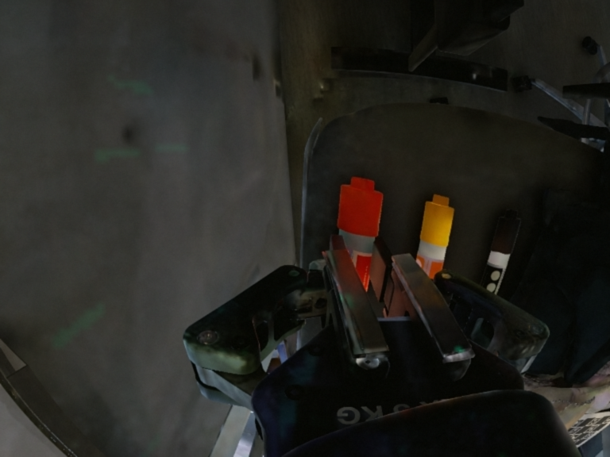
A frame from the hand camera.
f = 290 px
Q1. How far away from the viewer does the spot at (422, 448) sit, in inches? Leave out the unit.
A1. 1.2

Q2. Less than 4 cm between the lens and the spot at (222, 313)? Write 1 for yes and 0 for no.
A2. 0

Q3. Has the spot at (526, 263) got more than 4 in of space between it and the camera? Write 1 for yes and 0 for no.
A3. 1

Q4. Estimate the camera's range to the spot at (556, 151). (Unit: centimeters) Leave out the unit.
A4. 15.0

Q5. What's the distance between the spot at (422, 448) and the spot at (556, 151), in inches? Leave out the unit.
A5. 8.9

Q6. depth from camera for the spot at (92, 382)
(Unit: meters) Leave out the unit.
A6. 0.182

